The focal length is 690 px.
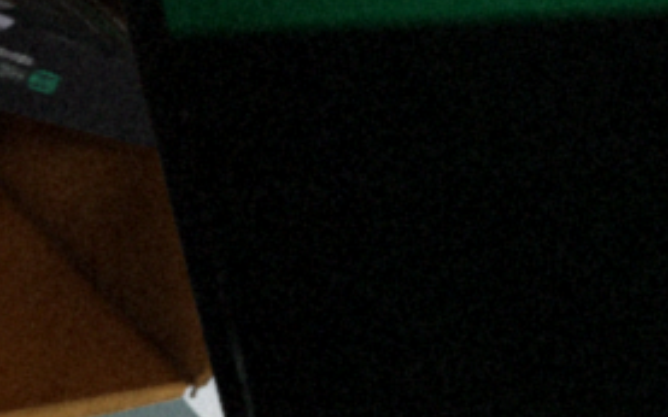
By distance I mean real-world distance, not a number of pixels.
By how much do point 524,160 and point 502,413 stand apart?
0.022 metres

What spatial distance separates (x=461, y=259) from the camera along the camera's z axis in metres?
0.050

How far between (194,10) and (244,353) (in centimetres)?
2.5

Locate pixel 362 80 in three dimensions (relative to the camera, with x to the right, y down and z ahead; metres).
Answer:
(0.002, -0.008, 0.046)

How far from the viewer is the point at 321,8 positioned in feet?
0.147

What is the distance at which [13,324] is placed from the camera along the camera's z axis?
32.1 cm

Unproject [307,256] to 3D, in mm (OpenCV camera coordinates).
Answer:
(-2, 4, 51)

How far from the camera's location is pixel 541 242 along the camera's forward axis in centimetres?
4.9

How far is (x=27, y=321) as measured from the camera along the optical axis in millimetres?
328

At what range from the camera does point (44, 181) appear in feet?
1.334

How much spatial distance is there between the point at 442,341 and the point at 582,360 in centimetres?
1.1

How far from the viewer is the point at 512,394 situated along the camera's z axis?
2.12 inches

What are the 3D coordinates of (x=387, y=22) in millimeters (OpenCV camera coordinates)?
(4, -11, 45)

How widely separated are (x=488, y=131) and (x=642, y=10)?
0.48 inches

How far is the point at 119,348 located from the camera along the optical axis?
347 mm

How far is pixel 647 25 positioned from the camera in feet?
0.140
